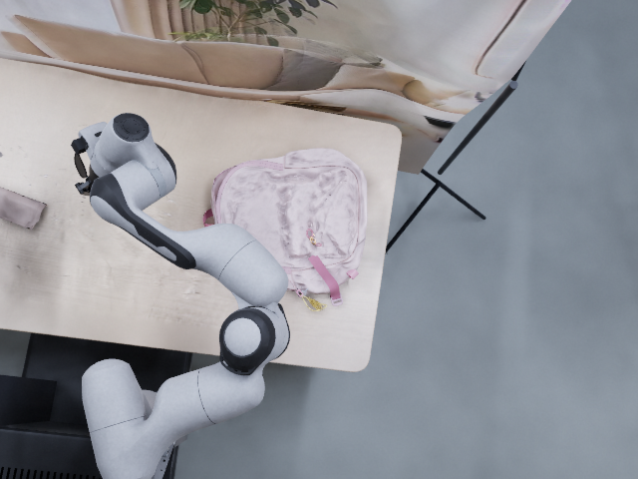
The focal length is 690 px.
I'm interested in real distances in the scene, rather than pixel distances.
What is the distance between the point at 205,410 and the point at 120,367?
0.664ft

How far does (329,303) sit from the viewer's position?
5.936ft

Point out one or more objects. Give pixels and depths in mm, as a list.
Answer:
- pink school bag (324, 187): 1818 mm

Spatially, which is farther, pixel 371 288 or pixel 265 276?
pixel 371 288

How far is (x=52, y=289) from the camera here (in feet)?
5.72

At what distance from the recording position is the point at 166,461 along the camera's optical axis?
1653 mm

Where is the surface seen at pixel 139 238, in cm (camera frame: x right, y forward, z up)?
(-35.0, 133.8, 0.3)

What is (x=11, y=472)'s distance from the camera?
5.637 feet

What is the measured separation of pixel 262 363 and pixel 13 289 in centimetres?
81.3

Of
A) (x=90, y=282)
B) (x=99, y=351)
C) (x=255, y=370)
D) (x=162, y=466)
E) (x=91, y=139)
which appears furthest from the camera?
(x=99, y=351)

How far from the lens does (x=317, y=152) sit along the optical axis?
1.85 meters

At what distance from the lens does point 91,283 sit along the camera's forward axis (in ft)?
5.76

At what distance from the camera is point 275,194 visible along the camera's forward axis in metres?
1.81

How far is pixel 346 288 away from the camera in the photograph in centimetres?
182.3

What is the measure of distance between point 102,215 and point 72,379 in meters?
1.13

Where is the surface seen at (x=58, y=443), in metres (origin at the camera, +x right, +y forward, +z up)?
(-0.660, 1.745, -0.516)

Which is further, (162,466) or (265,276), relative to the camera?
(162,466)

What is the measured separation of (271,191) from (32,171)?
0.63 m
